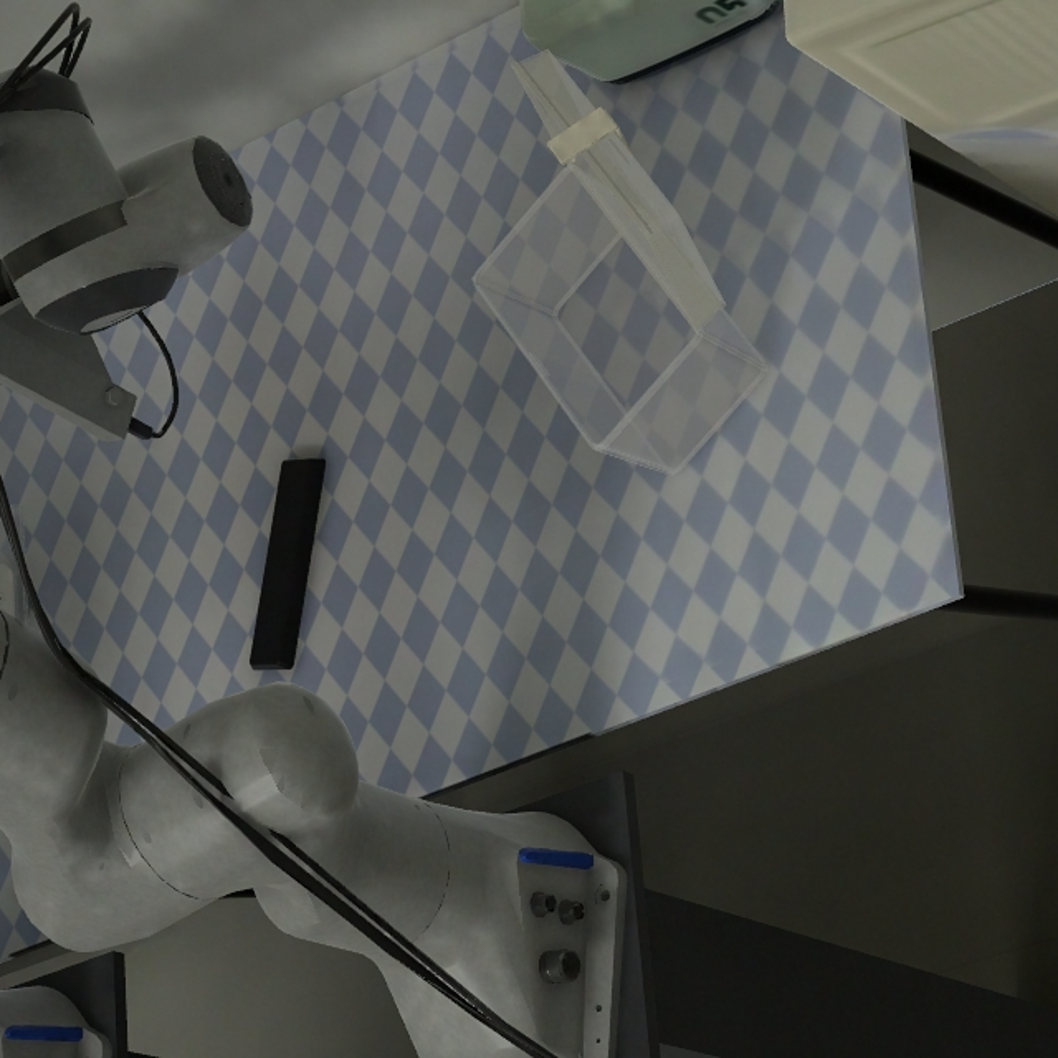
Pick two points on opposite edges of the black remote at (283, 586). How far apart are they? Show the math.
Real size ≈ 16.7 cm
Endpoints: (270, 669), (304, 458)
Size in the image = √((304 − 270)² + (669 − 458)²) = 214 px
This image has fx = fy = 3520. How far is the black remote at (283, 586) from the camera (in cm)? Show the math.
Depth = focal length × real size / size in the image = 3520 × 16.7 / 214 = 274.7 cm
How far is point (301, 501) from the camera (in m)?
2.71
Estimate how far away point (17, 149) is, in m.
2.37
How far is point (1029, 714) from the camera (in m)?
3.17
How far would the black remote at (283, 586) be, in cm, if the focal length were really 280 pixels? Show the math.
Depth = focal length × real size / size in the image = 280 × 16.7 / 214 = 21.9 cm
